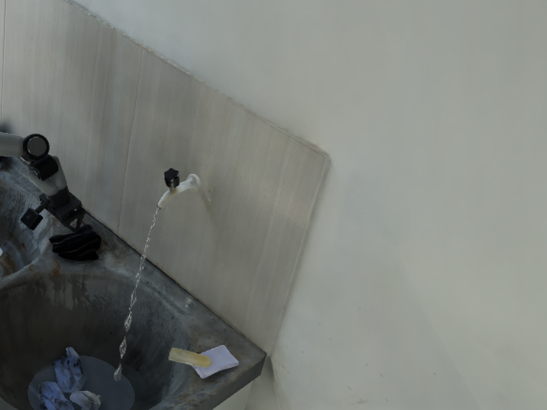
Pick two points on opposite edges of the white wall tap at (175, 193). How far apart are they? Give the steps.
Real size ≈ 11.6 cm
Opposite edges: (156, 205), (198, 179)
Size in pixels = sqrt((198 - 156)^2 + (205 - 179)^2) = 49 px
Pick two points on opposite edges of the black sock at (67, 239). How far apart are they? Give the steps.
Real size ≈ 12.3 cm
Opposite edges: (52, 245), (94, 230)
Size in pixels = sqrt((94 - 52)^2 + (245 - 230)^2) = 45 px
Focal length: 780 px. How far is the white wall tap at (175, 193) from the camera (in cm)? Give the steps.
Distance from the camera = focal length * real size / size in pixels = 780 * 11.6 / 49 = 184.7 cm
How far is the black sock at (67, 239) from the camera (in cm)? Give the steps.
Distance from the camera = focal length * real size / size in pixels = 780 * 12.3 / 45 = 213.2 cm
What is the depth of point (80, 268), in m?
2.004
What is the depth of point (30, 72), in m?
2.134
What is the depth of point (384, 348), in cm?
157.5
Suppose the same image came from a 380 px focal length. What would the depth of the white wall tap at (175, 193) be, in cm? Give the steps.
Distance from the camera = focal length * real size / size in pixels = 380 * 11.6 / 49 = 90.0 cm
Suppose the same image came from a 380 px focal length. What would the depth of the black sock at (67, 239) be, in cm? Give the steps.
Distance from the camera = focal length * real size / size in pixels = 380 * 12.3 / 45 = 103.9 cm
